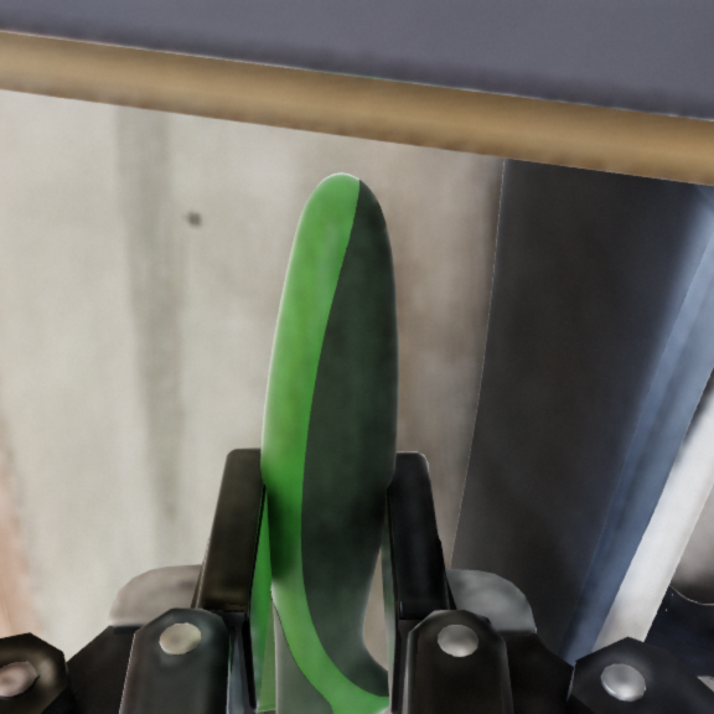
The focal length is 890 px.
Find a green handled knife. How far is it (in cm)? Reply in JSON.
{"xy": [342, 518], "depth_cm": 13.4}
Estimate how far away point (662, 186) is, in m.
0.09
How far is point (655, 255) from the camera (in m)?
0.09
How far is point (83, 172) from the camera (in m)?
0.13
